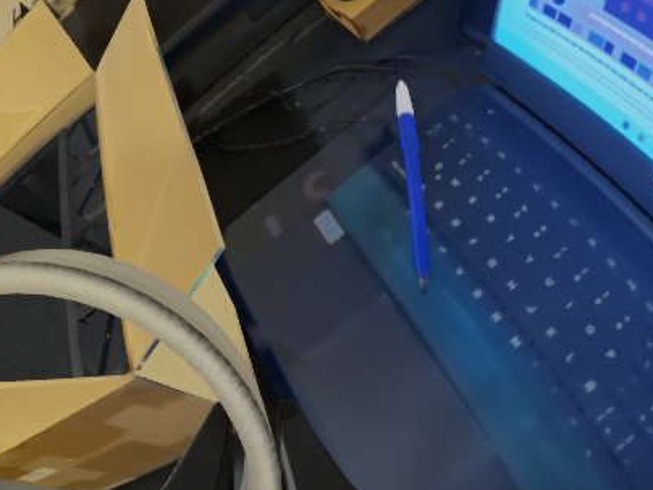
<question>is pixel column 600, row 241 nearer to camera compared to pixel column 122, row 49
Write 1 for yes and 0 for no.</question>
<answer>1</answer>
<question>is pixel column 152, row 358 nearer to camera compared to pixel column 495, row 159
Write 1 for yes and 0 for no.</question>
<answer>1</answer>
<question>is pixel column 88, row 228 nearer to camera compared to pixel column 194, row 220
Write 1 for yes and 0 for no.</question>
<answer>0</answer>
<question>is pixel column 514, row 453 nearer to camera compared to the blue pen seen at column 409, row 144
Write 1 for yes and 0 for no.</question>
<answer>1</answer>
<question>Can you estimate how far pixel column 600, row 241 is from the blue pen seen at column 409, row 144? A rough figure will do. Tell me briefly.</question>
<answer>~14 cm</answer>
